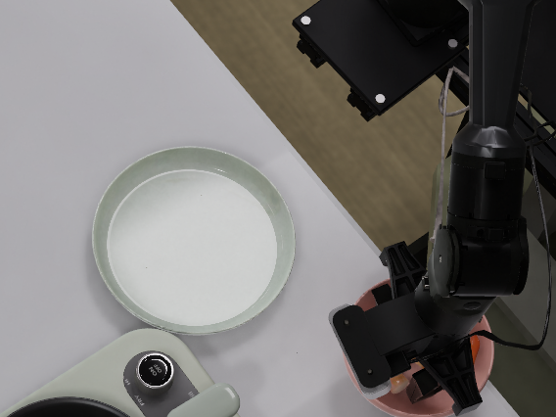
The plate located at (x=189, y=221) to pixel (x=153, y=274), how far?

0.06 metres

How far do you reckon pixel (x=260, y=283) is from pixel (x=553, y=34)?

0.41 metres

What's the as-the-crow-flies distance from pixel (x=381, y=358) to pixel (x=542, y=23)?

0.50 metres

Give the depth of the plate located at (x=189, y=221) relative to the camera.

1.95 metres

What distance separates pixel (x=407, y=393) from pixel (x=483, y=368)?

0.07 metres

